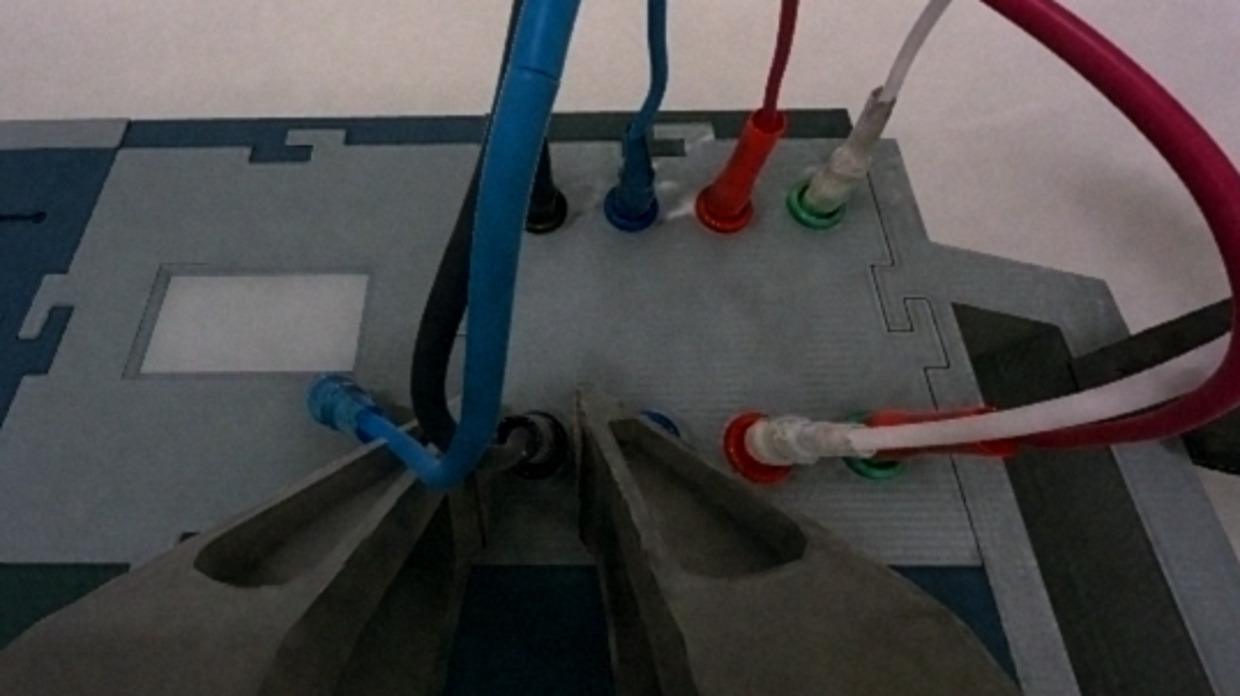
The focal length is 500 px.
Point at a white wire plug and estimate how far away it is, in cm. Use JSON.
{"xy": [865, 127], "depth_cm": 10.0}
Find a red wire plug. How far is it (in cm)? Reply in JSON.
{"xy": [736, 183], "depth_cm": 11.1}
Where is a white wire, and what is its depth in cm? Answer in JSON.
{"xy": [1174, 381], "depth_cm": 4.6}
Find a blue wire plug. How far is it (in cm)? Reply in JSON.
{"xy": [632, 199], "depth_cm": 11.4}
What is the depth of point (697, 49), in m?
0.26
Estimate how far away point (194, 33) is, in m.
0.28
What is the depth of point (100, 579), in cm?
9.6
